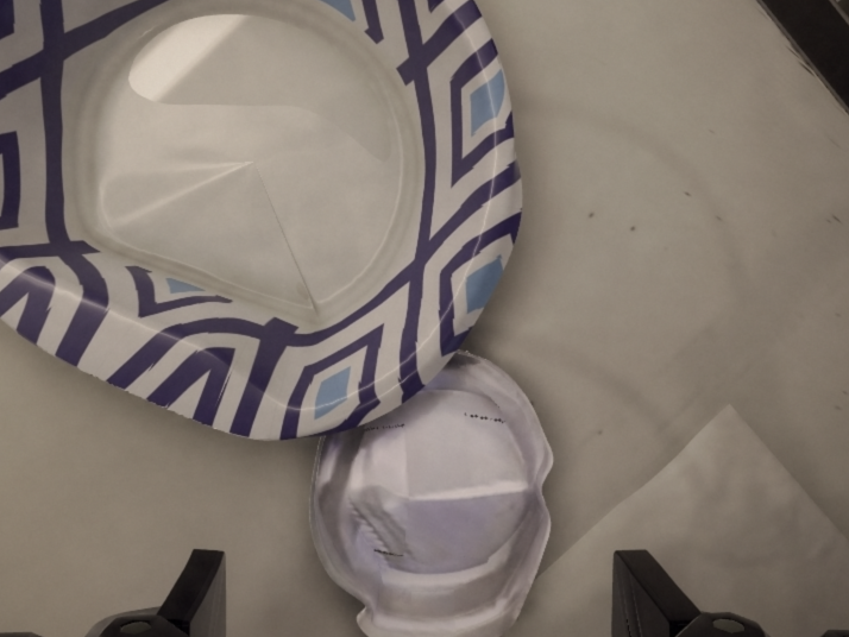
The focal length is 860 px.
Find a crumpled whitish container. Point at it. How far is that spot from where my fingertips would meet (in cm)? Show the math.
Where the fingertips would meet: pixel (417, 568), depth ~ 20.1 cm
Crumpled whitish container: pixel (495, 519), depth ~ 25.1 cm
Forward = object depth - fingertip depth = 25.1 - 20.1 = 5.0 cm
Right of the fingertips ~ 2.5 cm
Down from the fingertips ~ 0.1 cm
Distance = sqrt(forward**2 + right**2 + down**2) = sqrt(5.0**2 + 2.5**2 + 0.1**2) = 5.6 cm
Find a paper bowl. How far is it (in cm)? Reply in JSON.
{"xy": [42, 98], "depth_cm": 23.0}
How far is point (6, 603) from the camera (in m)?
0.260
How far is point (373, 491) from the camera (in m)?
0.245
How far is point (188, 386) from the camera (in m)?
0.220
